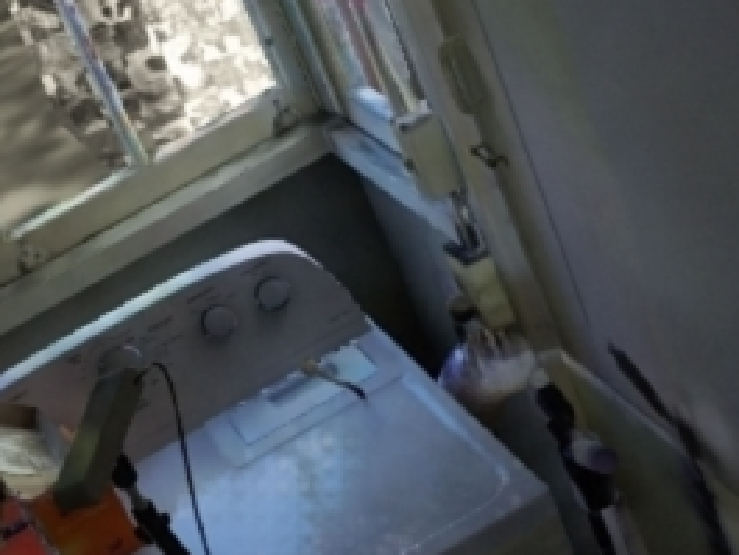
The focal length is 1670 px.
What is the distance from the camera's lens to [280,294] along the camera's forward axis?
2.376 m

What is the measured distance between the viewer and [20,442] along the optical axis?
215.6cm

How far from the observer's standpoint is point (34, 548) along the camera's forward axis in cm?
201.3

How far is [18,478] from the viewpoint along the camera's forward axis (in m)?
2.034

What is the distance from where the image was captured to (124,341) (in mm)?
2351

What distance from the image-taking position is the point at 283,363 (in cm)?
239.3

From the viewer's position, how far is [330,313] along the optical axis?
2406 millimetres

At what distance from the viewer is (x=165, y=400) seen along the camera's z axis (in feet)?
7.734

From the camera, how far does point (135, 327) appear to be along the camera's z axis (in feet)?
7.727
